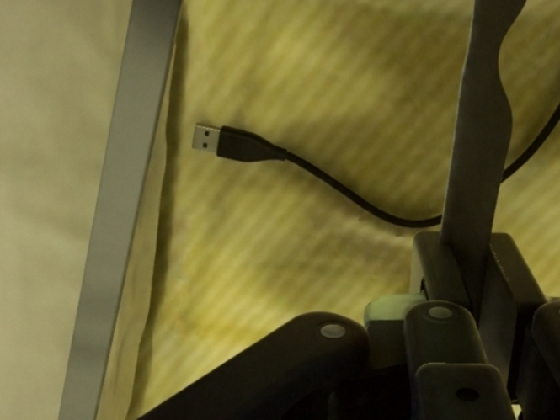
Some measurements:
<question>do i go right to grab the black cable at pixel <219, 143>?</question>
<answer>No</answer>
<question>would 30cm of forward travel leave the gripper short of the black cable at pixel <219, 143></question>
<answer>No</answer>
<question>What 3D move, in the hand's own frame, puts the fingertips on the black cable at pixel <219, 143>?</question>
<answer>8.1cm left / 2.6cm down / 19.8cm forward</answer>
